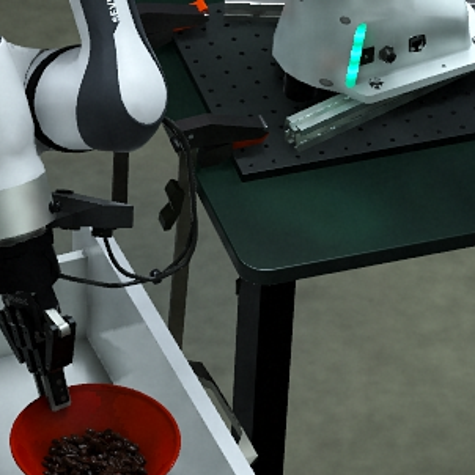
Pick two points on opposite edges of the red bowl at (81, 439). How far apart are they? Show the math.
True span ≈ 15.9 cm
Opposite edges: (9, 446), (180, 446)
Apparent span = 180 - 9 = 171 px
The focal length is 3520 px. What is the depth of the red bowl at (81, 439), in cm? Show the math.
Depth = focal length * true span / apparent span = 3520 * 15.9 / 171 = 327.3 cm
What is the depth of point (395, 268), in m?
5.014
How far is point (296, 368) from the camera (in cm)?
484.7
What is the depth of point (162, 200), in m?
5.103
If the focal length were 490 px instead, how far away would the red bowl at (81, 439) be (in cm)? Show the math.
Depth = focal length * true span / apparent span = 490 * 15.9 / 171 = 45.6 cm
